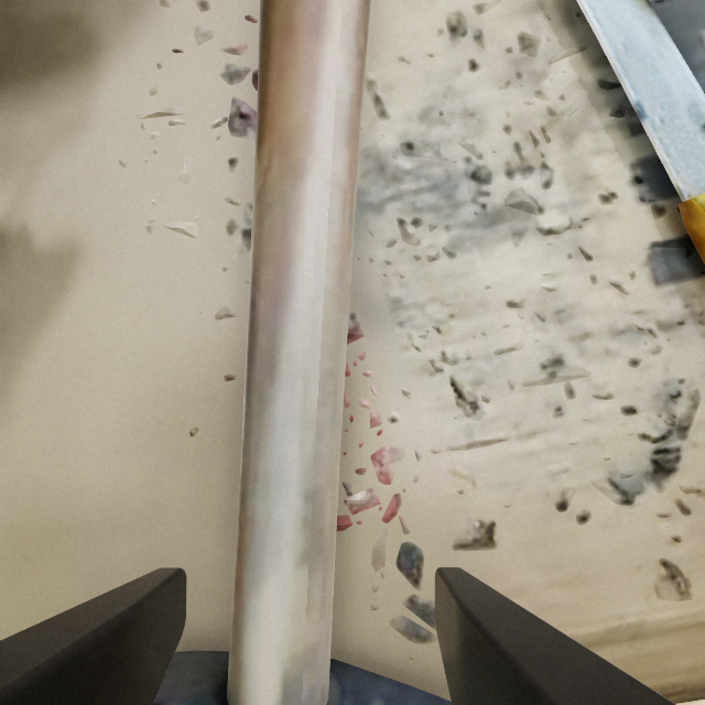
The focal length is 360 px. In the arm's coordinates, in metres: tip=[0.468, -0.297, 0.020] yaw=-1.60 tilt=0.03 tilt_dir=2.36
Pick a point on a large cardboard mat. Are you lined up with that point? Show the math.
Large cardboard mat: at (590, 584)
Where the gripper would land: (327, 516)
Offset right in the image ≈ 0.082 m
Offset up in the image ≈ -0.030 m
Image right, in the arm's axes = (cos(yaw), sin(yaw)) = (cos(-1.60), sin(-1.60)) = (-0.029, -1.000)
Image up, in the arm's axes = (-sin(yaw), cos(yaw)) = (1.000, -0.029)
Move = offset right × image right + offset up × image up = 0.082 × (-0.029, -1.000) + (-0.030) × (1.000, -0.029) = (-0.032, -0.081) m
New position = tip + move = (0.468, -0.297) + (-0.032, -0.081) = (0.436, -0.378) m
Distance to move = √((-0.032)² + (-0.081)²) = 0.087 m
Lined up (within 0.02 m)? 0.087 ≥ 0.02, so no
